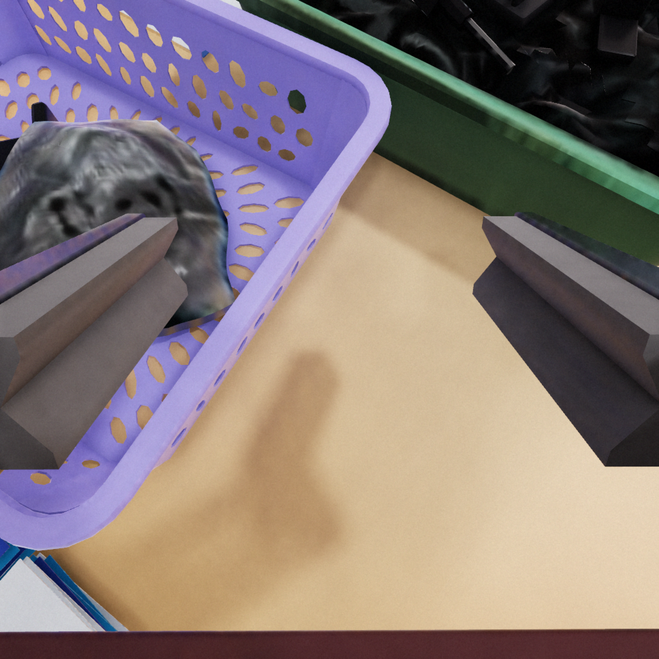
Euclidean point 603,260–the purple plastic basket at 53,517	0.133 m.
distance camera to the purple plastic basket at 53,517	0.114 m.
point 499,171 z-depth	0.184 m.
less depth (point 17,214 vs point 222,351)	Point 222,351.
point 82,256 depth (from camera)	0.078 m.
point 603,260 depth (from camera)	0.073 m.
